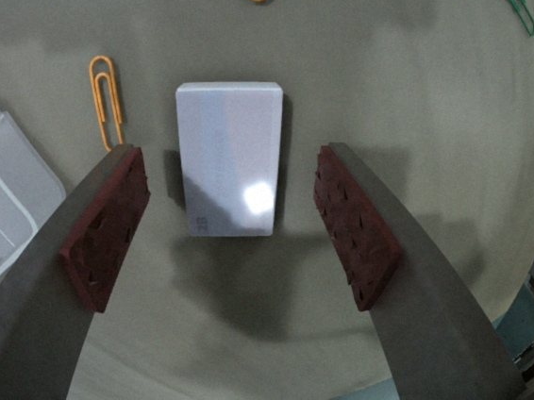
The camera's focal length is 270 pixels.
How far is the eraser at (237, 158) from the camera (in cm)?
7.7
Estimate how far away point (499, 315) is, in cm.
19.4
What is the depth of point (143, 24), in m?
0.067
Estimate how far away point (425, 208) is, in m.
0.102
